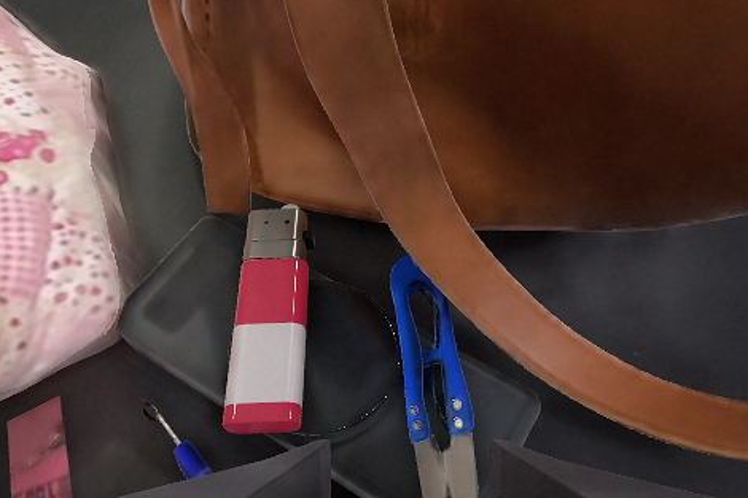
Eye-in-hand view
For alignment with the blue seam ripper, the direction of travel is left.
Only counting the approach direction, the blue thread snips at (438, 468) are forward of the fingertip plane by 0.038 metres.
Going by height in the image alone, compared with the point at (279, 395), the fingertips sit lower.
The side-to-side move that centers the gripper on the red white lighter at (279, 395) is 0.039 metres left.
